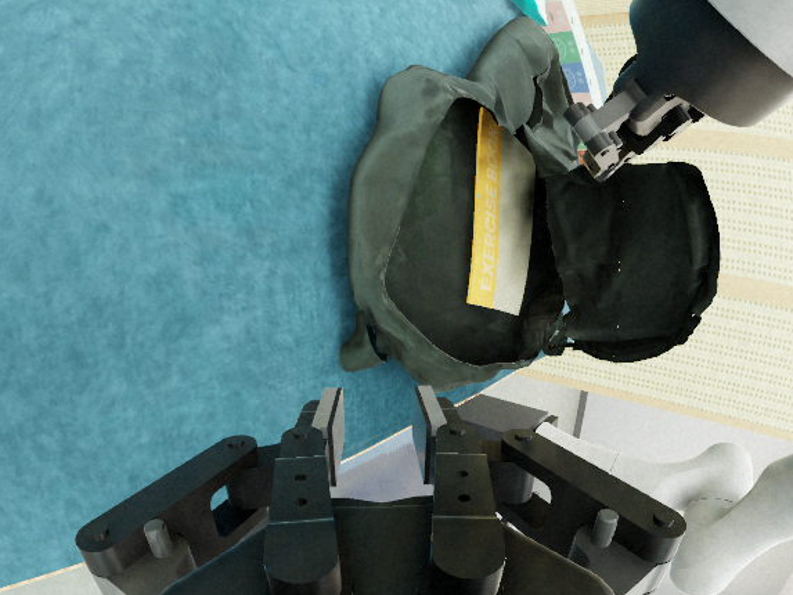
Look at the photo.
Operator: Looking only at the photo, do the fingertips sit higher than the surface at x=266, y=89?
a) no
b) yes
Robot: a) no
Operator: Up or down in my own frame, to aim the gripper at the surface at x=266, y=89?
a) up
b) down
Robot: a) up
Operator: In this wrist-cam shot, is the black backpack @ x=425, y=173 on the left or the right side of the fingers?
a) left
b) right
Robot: b) right
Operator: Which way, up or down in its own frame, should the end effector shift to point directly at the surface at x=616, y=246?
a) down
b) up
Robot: b) up
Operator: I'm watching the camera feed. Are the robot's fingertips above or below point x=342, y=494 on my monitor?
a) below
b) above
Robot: b) above
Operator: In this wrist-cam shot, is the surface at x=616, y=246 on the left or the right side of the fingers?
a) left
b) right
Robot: b) right
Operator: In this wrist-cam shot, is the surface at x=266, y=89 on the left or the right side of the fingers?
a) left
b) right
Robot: a) left
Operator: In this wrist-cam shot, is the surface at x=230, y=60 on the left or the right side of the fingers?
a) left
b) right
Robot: a) left
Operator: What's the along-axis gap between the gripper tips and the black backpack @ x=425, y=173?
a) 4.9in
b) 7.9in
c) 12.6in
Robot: b) 7.9in
